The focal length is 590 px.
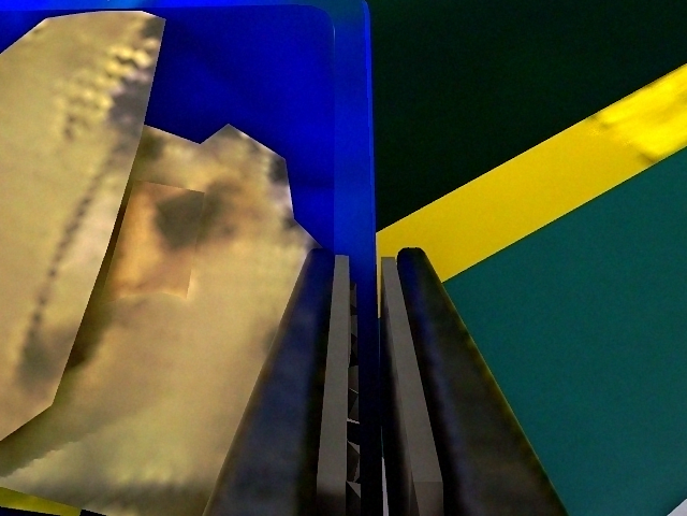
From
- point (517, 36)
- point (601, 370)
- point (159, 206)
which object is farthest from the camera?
point (517, 36)

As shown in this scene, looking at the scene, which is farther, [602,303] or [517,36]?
[517,36]

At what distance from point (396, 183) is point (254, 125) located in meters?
0.12

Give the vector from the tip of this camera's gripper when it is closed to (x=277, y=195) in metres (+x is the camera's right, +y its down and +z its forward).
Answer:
(-0.017, -0.024, 0.028)

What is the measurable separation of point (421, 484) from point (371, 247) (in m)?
0.05

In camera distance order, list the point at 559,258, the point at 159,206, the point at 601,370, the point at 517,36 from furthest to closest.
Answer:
the point at 517,36 > the point at 559,258 > the point at 601,370 > the point at 159,206

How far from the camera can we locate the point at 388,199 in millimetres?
246

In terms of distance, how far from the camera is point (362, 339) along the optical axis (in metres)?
0.08

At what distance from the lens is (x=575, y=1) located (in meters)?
0.30

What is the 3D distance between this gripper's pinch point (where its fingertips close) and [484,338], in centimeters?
11.8

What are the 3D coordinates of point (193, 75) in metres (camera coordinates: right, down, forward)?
(-0.033, -0.041, 0.131)

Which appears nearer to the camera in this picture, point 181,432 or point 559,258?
point 181,432

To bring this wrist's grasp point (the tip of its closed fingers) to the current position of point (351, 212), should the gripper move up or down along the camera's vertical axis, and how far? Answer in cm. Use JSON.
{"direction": "up", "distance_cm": 1.8}

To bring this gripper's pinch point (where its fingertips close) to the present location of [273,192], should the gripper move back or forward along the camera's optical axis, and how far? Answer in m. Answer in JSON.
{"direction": "forward", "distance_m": 0.029}

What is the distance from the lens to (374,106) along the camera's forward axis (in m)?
0.28

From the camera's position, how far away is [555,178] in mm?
230

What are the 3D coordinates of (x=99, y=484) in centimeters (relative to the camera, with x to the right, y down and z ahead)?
(-3.4, 3.1, 8.1)

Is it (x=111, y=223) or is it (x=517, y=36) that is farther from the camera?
(x=517, y=36)

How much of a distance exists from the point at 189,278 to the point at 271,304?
15mm

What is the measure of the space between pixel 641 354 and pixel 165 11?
165 mm

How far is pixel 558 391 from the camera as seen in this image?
18.3 cm

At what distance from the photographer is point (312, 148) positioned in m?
0.14

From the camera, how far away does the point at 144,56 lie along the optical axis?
0.375 ft

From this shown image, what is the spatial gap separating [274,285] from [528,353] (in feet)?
0.38

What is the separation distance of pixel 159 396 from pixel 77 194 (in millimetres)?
37

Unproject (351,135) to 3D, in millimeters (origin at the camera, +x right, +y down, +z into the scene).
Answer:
(1, -20, 96)

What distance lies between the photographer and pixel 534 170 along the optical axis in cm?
23.5
